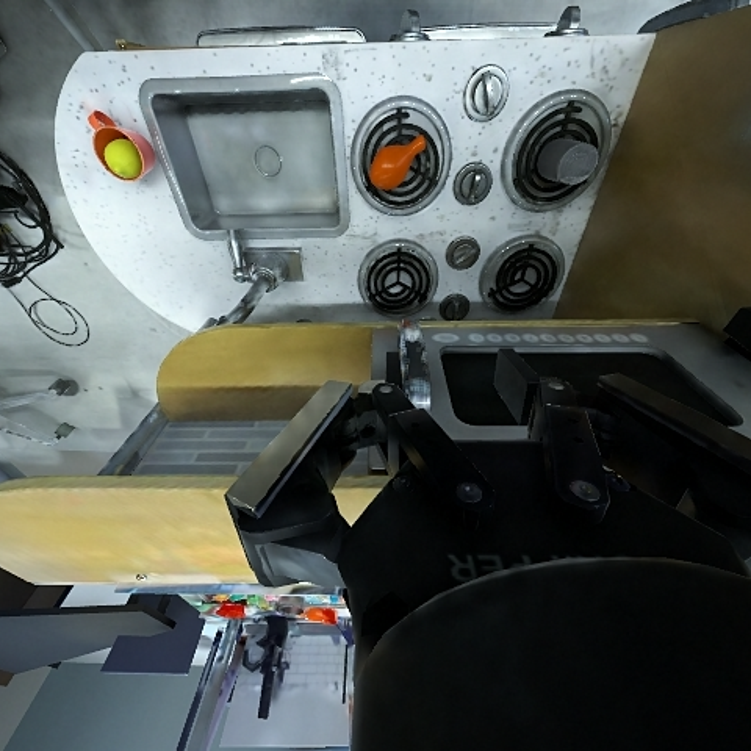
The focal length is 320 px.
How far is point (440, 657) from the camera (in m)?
0.038
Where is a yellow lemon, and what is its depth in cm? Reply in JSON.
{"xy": [122, 161], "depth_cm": 39.6}
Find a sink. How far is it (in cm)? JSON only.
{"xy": [241, 166], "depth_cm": 50.0}
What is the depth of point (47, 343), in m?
1.316
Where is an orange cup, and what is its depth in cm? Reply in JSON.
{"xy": [102, 140], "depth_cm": 40.2}
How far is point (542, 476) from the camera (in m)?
0.083
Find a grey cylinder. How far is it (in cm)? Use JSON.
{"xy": [559, 155], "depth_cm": 37.2}
